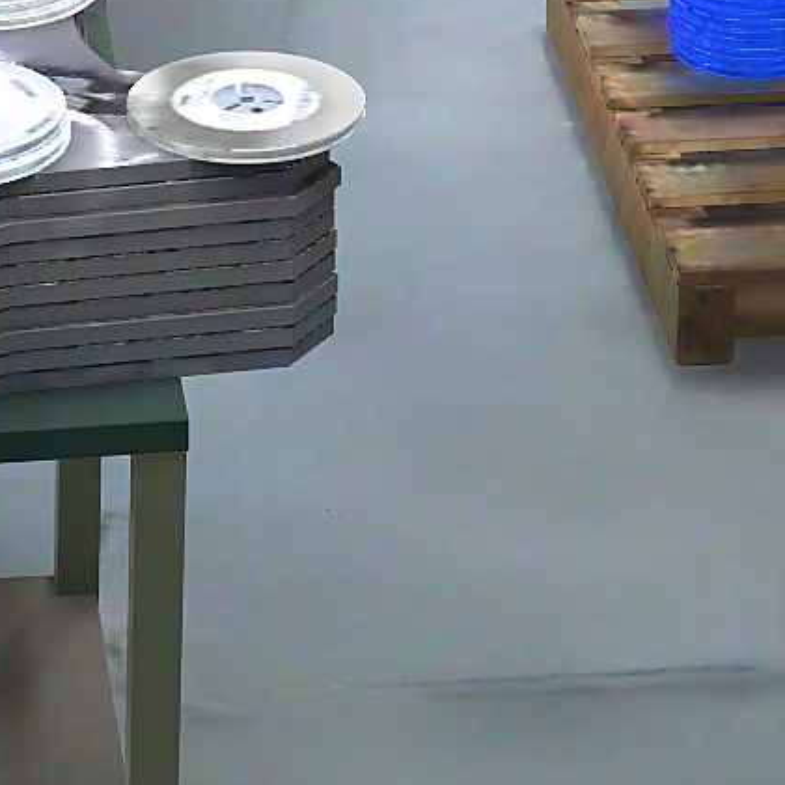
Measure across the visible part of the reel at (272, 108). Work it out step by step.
Physical span ≈ 17.7 cm
Edge pixels: (127, 108), (365, 108)
Apparent span = 365 - 127 = 238 px
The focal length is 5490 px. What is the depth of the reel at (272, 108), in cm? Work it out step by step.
Depth = focal length × physical span / apparent span = 5490 × 17.7 / 238 = 408.3 cm
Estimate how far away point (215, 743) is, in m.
5.010
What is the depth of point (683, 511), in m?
5.390
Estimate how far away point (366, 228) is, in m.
5.977
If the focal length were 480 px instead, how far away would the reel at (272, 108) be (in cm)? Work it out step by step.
Depth = focal length × physical span / apparent span = 480 × 17.7 / 238 = 35.7 cm
